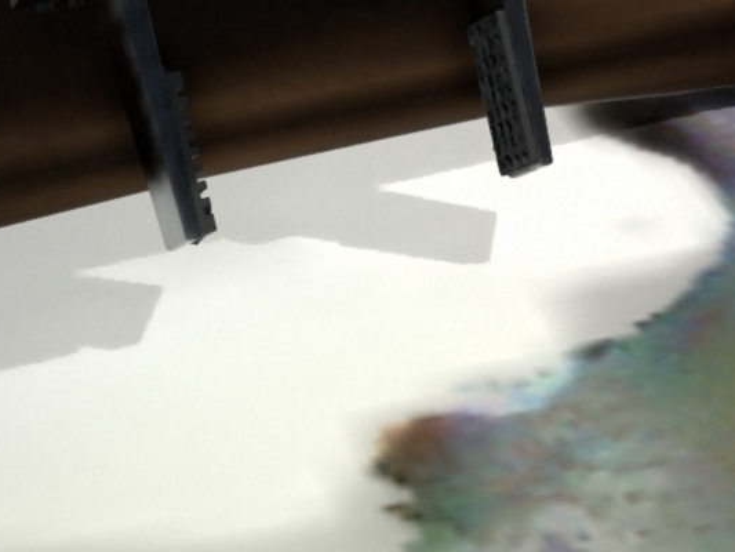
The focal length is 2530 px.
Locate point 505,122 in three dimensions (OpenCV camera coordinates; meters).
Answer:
(0.034, -0.038, 0.617)

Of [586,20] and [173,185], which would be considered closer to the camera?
[173,185]

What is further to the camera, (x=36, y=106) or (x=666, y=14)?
(x=666, y=14)

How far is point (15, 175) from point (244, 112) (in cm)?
5.9

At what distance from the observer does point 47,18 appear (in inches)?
24.82

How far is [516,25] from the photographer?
2.004ft

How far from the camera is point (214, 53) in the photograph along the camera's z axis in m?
0.618

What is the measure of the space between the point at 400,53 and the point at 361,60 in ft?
0.034

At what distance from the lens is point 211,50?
0.618 metres

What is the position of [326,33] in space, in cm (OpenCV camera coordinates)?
(-1.0, -6.0, 62.6)

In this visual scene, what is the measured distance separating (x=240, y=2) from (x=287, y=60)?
0.068ft

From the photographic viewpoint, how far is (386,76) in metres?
0.633

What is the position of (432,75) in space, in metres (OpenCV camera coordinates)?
(0.016, -0.051, 0.638)

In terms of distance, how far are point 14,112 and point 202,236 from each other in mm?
59

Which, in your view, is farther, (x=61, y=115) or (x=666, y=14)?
(x=666, y=14)

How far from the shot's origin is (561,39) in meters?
0.647

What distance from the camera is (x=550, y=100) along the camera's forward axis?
65.9cm

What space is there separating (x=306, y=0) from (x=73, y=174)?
73 millimetres

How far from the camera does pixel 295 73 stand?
624mm

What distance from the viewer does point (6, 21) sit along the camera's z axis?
631mm

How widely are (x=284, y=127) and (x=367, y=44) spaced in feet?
0.096
